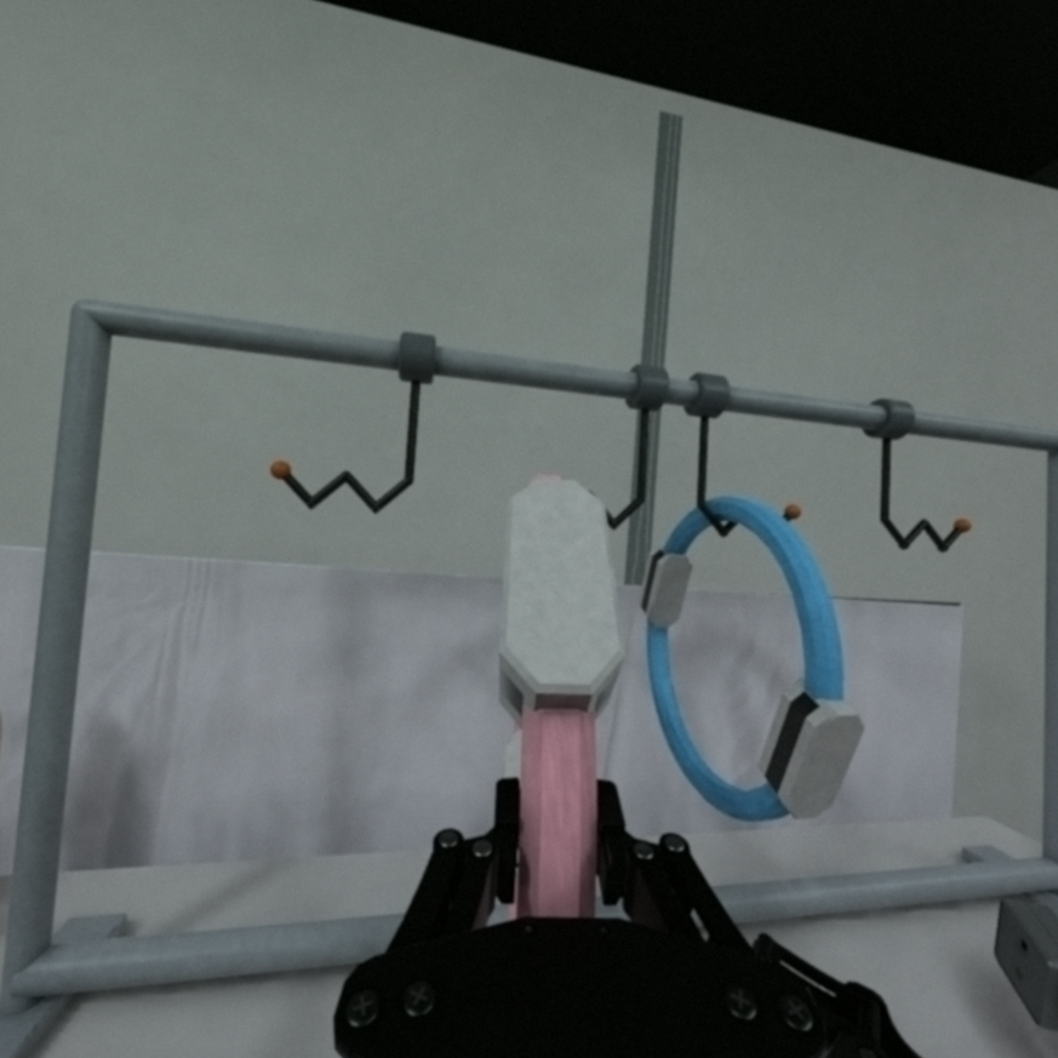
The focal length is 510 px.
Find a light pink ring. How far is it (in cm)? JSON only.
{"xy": [559, 644], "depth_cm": 15.3}
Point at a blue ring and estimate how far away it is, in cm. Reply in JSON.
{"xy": [812, 731], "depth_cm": 33.1}
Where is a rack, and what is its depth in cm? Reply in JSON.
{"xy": [30, 967], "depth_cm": 34.8}
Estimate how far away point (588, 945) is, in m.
0.11
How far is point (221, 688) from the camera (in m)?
0.59
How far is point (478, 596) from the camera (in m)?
0.65
